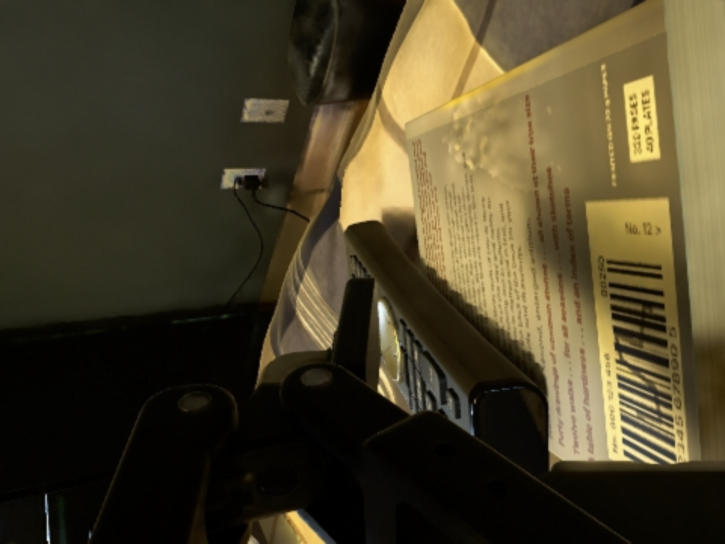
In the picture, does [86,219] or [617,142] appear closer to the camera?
[617,142]

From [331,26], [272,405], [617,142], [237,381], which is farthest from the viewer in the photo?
[237,381]

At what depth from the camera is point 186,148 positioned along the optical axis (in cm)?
178.6

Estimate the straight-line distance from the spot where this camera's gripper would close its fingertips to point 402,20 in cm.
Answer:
25.1

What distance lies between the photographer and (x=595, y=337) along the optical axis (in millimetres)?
156

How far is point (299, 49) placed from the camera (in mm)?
1484

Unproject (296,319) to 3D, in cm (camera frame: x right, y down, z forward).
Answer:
(-4.6, 3.3, 48.3)

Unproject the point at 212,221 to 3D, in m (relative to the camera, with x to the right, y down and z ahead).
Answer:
(-0.432, -0.146, 2.016)

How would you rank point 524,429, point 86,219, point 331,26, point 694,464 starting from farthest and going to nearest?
point 86,219, point 331,26, point 524,429, point 694,464

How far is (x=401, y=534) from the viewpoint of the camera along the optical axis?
0.092 metres

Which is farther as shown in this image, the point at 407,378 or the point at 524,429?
the point at 407,378

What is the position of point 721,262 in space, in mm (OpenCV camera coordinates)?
(65, -2, 122)

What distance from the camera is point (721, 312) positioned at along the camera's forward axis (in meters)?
0.123

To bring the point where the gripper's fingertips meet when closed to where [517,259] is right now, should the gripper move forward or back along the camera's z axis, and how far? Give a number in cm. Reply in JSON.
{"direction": "forward", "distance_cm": 2.9}

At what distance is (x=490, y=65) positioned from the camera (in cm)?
27.4

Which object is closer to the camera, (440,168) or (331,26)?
(440,168)

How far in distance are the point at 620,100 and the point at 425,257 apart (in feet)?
0.505

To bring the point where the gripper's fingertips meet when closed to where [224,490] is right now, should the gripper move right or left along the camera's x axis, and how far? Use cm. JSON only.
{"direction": "left", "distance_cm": 6.9}

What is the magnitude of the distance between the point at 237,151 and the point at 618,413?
1780mm

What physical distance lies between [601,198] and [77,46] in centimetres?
155.6

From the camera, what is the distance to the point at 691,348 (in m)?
0.123

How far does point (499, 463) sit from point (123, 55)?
5.325 ft

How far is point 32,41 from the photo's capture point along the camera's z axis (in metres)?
1.444

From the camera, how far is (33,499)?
1.700 meters

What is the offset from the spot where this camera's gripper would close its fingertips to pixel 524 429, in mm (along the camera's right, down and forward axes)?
(-3, 40, 23)

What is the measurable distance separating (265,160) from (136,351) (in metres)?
0.660

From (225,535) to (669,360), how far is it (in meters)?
0.087
